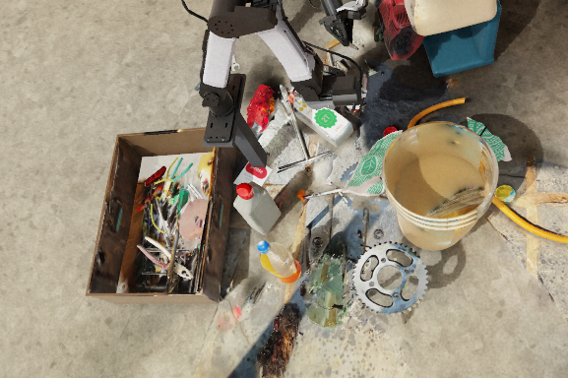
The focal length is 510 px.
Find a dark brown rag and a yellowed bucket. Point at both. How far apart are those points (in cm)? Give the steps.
Dark brown rag: at (273, 359), depth ≈ 134.9 cm
Yellowed bucket: at (443, 160), depth ≈ 133.1 cm
Difference in the image plane ≈ 68.3 cm
Depth difference = 134.9 - 133.1 = 1.8 cm
Distance = √(difference in the image plane² + depth difference²) = √(68.3² + 1.8²) = 68.3 cm
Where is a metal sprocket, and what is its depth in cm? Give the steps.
Location: (400, 301)
Edges: (356, 261), (422, 294)
Span in pixels = √((422 - 356)² + (294 - 261)²) = 74 px
True span ≈ 17.1 cm
Depth = focal length · true span / span in pixels = 510 · 17.1 / 74 = 117.9 cm
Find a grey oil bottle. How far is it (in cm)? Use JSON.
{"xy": [262, 202], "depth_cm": 137.6}
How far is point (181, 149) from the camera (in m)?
1.643
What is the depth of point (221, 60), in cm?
109.0
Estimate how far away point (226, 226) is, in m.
1.533
